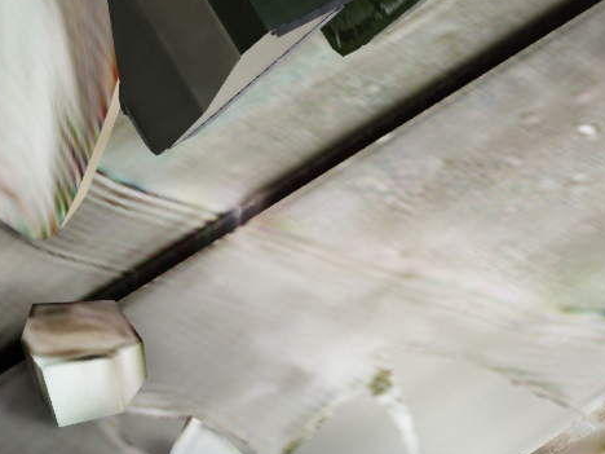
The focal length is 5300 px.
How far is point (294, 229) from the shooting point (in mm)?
1070

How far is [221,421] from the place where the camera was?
1020mm

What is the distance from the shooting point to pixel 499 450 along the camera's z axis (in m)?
1.02

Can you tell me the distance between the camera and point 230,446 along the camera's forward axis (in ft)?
3.29

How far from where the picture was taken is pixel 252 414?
1.02m

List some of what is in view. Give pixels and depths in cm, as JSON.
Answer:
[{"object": "chunky chip", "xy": [101, 370], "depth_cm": 101.4}]

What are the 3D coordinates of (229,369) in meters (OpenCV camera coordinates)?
(-0.014, 0.028, 1.033)

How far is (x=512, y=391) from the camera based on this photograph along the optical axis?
103.2cm

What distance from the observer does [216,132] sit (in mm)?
1096

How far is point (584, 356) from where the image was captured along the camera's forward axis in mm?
1042
